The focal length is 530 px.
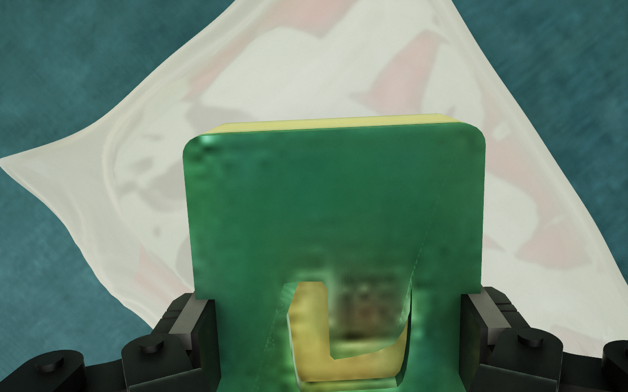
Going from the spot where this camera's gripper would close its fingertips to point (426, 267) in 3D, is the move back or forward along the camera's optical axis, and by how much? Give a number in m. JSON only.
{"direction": "back", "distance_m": 0.022}

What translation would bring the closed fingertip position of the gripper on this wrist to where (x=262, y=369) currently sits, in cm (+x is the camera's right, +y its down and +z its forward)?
(-2.0, 1.3, -1.4)

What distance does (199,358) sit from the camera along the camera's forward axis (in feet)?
0.384

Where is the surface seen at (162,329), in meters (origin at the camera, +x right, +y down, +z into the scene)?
(-0.036, 0.032, 0.127)

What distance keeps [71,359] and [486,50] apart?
0.610ft

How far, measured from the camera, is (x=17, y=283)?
24.5 centimetres

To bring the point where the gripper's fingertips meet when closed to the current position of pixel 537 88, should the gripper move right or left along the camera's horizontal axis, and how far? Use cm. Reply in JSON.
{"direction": "right", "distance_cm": 8.6}

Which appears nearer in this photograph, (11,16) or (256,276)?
(256,276)

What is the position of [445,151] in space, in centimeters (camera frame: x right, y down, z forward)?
(3.1, -1.0, 12.2)

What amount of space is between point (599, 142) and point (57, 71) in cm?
23.0

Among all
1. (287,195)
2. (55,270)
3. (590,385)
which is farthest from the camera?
(55,270)

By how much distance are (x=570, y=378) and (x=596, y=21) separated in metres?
0.164

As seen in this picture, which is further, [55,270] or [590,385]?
[55,270]

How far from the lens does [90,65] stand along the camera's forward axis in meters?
0.221

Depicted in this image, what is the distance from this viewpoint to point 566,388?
9.9 centimetres

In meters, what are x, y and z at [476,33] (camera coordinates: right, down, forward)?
(0.066, -0.066, 0.213)

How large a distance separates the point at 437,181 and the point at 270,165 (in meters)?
0.040

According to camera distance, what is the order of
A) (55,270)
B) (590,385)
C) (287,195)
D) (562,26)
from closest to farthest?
(590,385) < (287,195) < (562,26) < (55,270)

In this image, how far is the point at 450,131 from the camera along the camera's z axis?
0.121m

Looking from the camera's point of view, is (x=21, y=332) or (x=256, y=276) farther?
(x=21, y=332)

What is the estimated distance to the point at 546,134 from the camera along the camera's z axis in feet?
0.726

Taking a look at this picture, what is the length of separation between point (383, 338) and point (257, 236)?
0.041 m

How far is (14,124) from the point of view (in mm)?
227

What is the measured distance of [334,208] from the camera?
12.6cm

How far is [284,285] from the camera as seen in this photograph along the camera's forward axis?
5.17 inches

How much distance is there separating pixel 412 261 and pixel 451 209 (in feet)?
0.052

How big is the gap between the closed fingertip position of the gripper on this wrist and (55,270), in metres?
0.156
